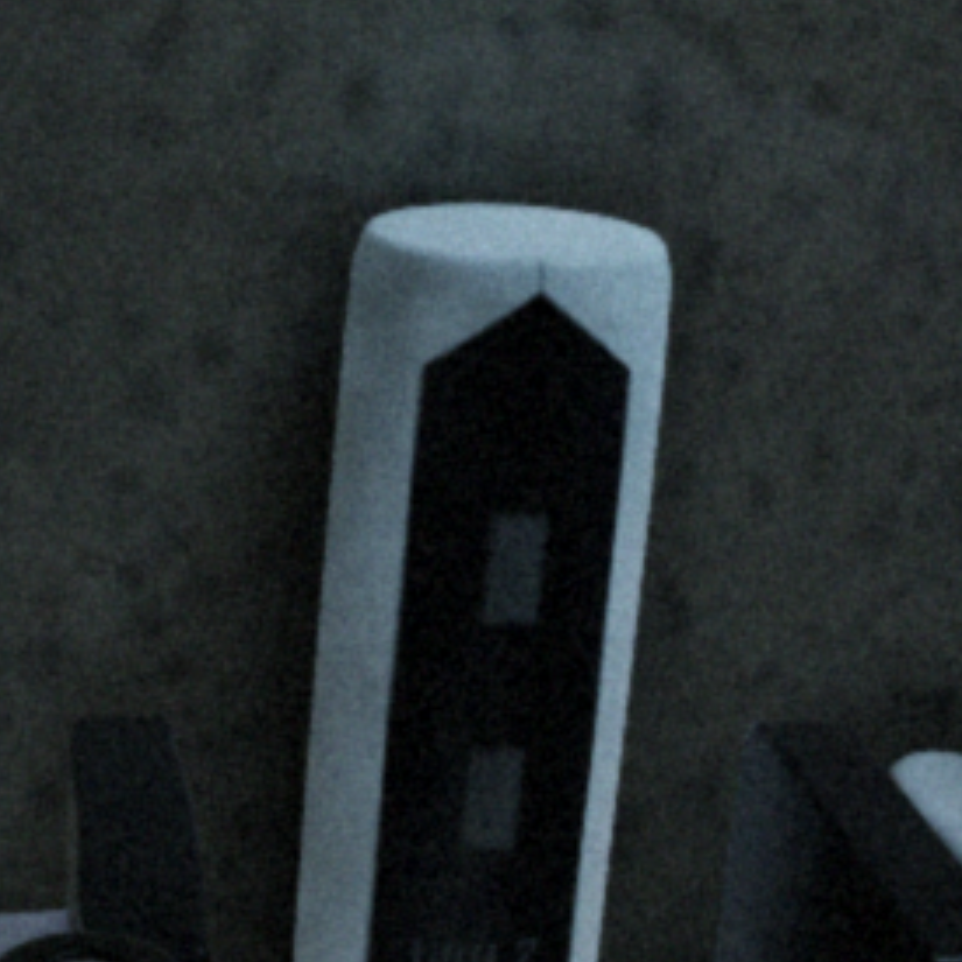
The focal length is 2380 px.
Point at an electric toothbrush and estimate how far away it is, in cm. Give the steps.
Position in the image: (515, 460)
Endpoints: (308, 757), (615, 787)
Apparent size = sqrt((615 - 308)**2 + (787 - 757)**2) = 308 px
True size ~ 2.4 cm
Depth = focal length * true size / apparent size = 2380 * 2.4 / 308 = 18.5 cm
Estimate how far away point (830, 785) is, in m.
0.160
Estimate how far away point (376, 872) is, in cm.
18.5
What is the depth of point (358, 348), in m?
0.174
